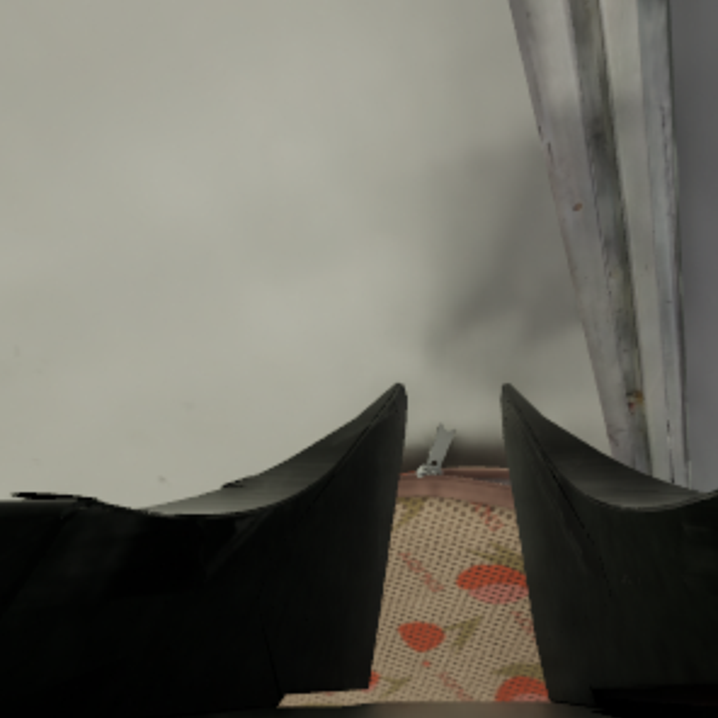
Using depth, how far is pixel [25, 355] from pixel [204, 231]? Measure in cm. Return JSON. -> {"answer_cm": 11}
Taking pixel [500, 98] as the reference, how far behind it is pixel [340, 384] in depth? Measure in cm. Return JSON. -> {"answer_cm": 8}
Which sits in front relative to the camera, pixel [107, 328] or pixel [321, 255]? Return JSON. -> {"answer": "pixel [321, 255]"}
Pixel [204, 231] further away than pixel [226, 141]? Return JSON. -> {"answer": true}
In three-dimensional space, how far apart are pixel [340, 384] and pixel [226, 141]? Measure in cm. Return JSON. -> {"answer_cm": 10}
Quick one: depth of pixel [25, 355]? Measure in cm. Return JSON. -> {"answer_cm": 20}
